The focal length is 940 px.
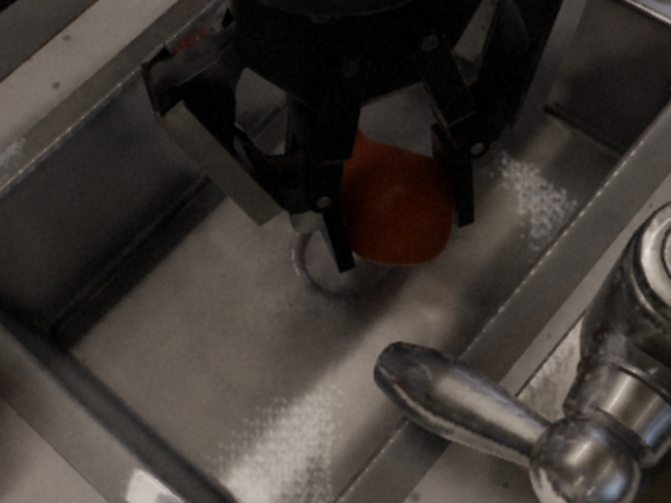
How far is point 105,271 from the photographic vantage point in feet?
1.262

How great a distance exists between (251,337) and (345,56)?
0.139 m

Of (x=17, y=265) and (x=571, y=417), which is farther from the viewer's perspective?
(x=17, y=265)

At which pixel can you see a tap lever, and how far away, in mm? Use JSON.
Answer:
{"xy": [451, 396], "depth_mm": 233}

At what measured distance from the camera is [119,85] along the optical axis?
342 millimetres

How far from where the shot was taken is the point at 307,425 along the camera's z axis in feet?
1.134

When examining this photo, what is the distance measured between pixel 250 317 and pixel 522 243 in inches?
4.38

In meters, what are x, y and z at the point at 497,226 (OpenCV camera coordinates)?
(0.065, -0.010, 0.375)

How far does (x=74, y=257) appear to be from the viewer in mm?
368

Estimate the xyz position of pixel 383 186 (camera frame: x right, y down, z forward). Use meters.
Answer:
(0.017, -0.023, 0.333)

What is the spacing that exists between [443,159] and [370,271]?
6.2 cm

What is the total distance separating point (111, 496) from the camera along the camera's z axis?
10.66 inches

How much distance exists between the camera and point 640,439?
0.209m

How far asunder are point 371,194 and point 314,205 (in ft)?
0.101

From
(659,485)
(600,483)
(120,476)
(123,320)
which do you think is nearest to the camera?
(600,483)

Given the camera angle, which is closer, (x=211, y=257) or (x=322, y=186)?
(x=322, y=186)

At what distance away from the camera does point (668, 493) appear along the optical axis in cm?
23.5

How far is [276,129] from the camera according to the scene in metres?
0.411
